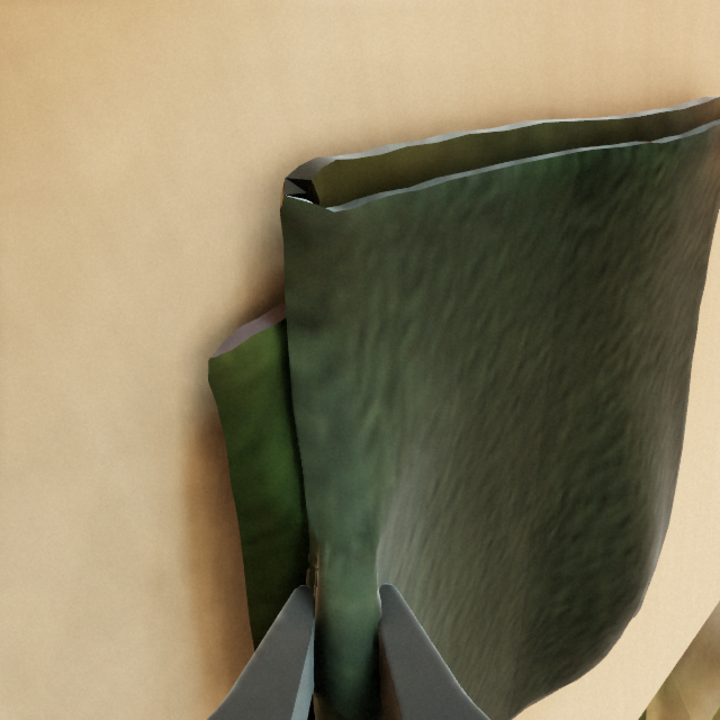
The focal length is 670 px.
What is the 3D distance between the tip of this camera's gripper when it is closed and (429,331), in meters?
0.049

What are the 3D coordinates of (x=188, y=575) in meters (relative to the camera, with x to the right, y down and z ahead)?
(-0.030, 0.037, 0.117)

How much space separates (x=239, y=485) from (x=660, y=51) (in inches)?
5.97

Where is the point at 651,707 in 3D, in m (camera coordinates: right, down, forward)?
(0.352, 0.418, 0.812)

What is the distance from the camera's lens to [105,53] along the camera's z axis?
0.273 feet

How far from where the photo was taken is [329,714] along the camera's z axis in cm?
8.8

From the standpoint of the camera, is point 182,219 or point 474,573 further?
point 474,573

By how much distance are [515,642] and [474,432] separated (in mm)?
80

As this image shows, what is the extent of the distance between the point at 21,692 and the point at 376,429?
6.6 centimetres

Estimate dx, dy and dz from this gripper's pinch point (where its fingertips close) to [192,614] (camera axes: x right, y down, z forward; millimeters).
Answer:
(-27, 5, 14)

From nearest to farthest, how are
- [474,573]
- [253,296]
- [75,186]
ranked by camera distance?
[75,186] < [253,296] < [474,573]

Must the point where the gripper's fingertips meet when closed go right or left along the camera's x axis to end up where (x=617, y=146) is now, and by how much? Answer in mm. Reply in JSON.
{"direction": "right", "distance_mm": 57}

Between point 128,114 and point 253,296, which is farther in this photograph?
point 253,296

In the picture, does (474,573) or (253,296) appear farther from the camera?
(474,573)

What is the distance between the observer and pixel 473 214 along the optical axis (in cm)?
11.9

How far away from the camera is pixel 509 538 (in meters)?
0.165

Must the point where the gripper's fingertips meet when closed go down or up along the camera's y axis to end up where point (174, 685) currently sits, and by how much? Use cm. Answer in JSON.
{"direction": "down", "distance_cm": 1.9}

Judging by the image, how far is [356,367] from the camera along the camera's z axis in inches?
3.96

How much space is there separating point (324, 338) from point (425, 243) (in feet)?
0.086

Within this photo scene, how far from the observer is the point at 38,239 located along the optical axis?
0.084m

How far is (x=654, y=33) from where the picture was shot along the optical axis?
0.165 metres

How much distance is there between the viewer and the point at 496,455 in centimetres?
15.0

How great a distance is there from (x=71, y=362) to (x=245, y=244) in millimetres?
31

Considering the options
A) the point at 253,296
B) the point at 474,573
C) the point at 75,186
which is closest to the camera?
the point at 75,186

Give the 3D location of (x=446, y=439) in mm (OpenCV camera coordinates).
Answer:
(16, 15, 128)

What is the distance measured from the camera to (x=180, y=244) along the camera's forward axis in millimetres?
98

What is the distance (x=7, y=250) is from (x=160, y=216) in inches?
0.80
